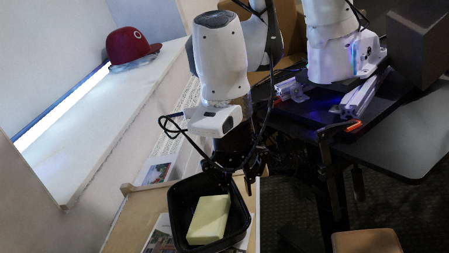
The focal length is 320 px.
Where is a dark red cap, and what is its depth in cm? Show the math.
Position in the image: (120, 50)
Edges: (125, 26), (138, 58)
Apparent size = sqrt((138 - 125)^2 + (58 - 26)^2) = 35 px
Real size: about 17.2 cm
Distance = focal length * real size / apparent size = 320 * 17.2 / 35 = 157.3 cm
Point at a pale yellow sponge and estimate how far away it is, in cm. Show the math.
Position in the image: (215, 211)
Edges: (193, 216), (226, 223)
Apparent size = sqrt((226 - 193)^2 + (223 - 216)^2) = 34 px
Real size: about 7.1 cm
Distance = focal length * real size / apparent size = 320 * 7.1 / 34 = 66.8 cm
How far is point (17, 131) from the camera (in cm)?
108.9
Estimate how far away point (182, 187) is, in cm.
74.3
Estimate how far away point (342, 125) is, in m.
0.690
